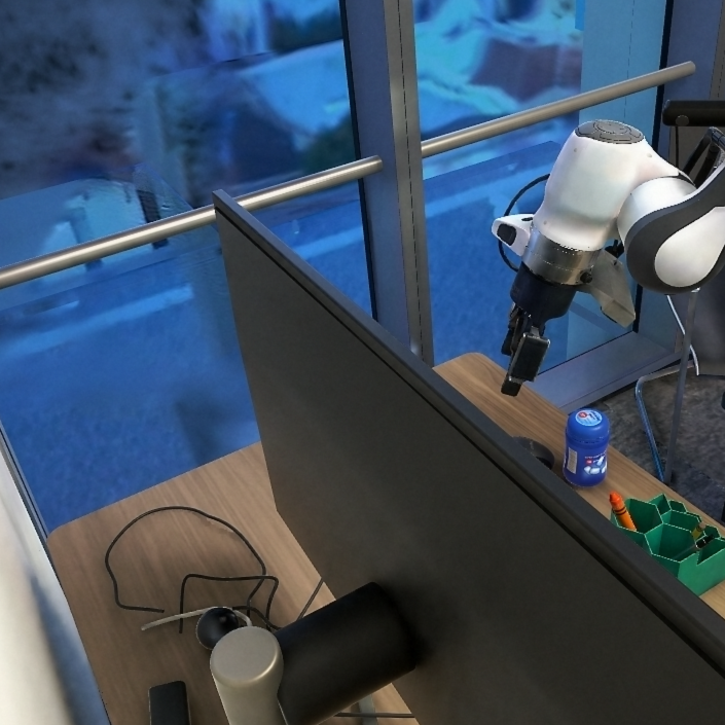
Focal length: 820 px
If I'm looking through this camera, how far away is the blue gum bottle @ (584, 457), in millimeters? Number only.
1087
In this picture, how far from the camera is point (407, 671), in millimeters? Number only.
597
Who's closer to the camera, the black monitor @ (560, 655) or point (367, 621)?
black monitor @ (560, 655)
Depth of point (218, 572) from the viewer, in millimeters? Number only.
1057
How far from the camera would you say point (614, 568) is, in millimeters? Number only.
369
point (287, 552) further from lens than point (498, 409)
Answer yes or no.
No.
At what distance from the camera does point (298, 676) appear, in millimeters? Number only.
561
